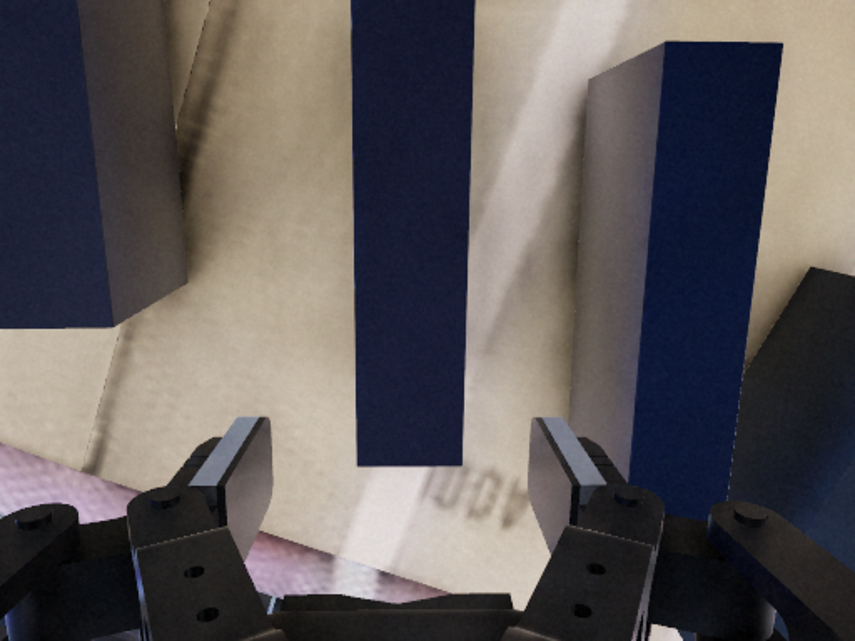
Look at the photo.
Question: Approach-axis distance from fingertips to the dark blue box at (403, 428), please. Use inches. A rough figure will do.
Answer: about 2 inches

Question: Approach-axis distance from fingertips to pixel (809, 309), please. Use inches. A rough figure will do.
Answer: about 4 inches

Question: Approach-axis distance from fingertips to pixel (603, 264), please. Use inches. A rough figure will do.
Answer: about 4 inches

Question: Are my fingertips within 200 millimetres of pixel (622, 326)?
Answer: yes

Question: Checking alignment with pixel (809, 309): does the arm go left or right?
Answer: right

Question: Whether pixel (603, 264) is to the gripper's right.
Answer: yes

